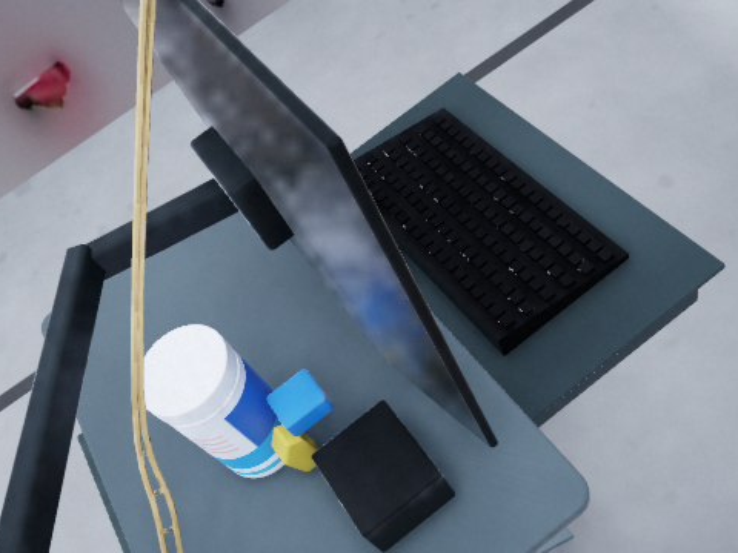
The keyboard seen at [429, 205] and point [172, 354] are 49.3 cm apart.
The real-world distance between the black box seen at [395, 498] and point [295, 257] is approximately 41.5 cm.
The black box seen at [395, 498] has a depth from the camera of 76.6 cm.
